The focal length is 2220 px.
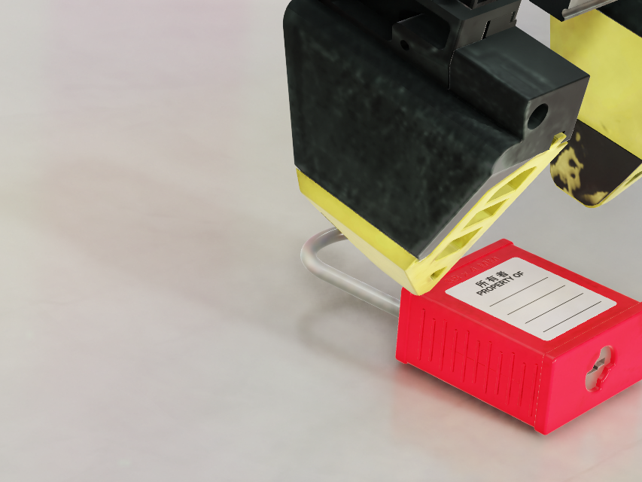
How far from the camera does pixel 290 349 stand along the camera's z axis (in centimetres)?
52.2

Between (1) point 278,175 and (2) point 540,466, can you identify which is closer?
(2) point 540,466

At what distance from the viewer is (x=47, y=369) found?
50.7 centimetres

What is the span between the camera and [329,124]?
45.8 cm

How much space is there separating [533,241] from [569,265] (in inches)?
0.59

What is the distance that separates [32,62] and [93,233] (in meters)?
0.113

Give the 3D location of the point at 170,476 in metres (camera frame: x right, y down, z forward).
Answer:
(-0.032, 0.050, 0.471)

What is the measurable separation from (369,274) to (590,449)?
0.090 metres

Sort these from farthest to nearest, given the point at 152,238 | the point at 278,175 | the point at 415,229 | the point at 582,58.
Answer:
the point at 278,175 > the point at 152,238 > the point at 582,58 > the point at 415,229

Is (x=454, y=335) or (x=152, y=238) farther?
(x=152, y=238)

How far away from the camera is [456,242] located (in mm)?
474

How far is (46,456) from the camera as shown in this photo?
0.474m

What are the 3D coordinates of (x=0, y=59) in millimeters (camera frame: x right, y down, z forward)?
(-96, -55, 665)

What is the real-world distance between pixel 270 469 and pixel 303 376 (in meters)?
0.040

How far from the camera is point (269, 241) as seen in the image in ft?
1.872

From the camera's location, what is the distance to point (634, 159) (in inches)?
20.45

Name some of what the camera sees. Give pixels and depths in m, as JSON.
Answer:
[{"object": "red padlock", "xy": [500, 304], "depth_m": 0.505}]

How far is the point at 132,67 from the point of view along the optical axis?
66.6cm
